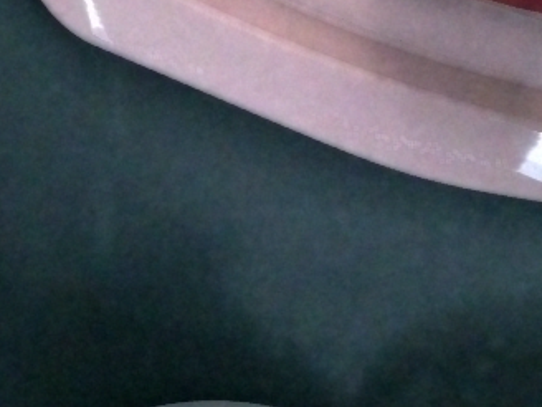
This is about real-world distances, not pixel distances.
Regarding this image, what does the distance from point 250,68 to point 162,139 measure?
0.025m

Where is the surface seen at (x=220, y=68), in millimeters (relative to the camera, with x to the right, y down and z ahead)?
(-9, -22, 89)

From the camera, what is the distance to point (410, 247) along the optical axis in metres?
0.116

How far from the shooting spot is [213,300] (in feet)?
0.384

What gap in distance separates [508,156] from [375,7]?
0.034m

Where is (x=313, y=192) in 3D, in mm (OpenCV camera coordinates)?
(8, -2, 111)

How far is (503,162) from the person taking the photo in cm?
9.8

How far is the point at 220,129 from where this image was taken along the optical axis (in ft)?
0.346

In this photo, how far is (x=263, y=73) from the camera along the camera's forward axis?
0.295ft

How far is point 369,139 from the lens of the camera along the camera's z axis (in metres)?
0.095

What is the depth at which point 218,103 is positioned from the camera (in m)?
0.104

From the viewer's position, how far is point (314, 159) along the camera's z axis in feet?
0.357

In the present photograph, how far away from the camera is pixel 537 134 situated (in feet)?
0.317

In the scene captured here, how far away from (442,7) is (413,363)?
74 millimetres

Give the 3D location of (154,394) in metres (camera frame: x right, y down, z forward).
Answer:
(-0.027, 0.043, 0.124)
